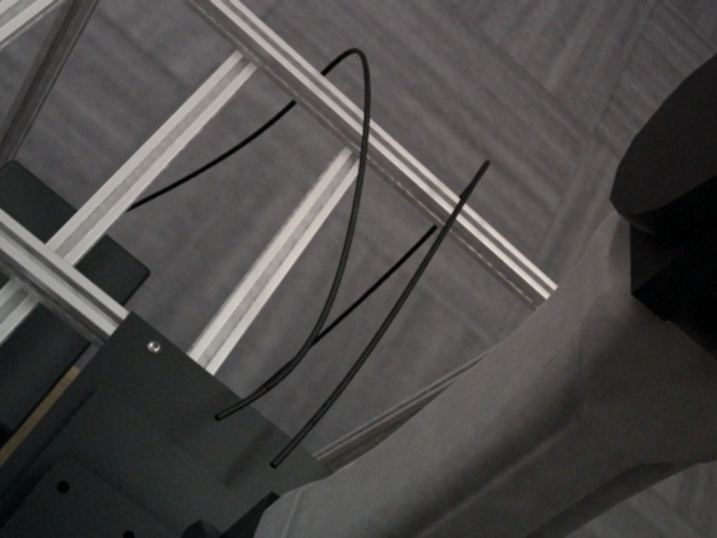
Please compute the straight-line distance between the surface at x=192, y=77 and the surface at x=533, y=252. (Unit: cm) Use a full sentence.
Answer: The straight-line distance between the surface at x=192, y=77 and the surface at x=533, y=252 is 65 centimetres.
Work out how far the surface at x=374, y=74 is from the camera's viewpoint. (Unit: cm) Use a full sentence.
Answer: Relative to the camera, the surface at x=374, y=74 sits at a depth of 176 centimetres.
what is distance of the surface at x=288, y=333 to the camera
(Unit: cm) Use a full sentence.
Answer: The distance from the camera to the surface at x=288, y=333 is 144 centimetres.
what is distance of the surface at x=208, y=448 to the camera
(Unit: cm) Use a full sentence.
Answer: The camera is separated from the surface at x=208, y=448 by 58 centimetres.
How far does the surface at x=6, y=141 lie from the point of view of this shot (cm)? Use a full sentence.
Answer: Along the camera's viewing axis, the surface at x=6, y=141 is 95 centimetres out.
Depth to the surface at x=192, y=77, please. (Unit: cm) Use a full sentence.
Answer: Looking through the camera, the surface at x=192, y=77 is about 154 centimetres away.
